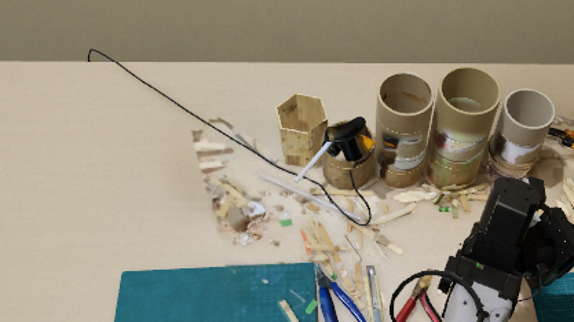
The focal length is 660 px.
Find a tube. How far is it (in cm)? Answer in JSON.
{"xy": [523, 143], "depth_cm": 103.5}
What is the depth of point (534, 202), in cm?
74.9
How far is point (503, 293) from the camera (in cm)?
69.3
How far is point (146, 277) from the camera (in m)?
1.015
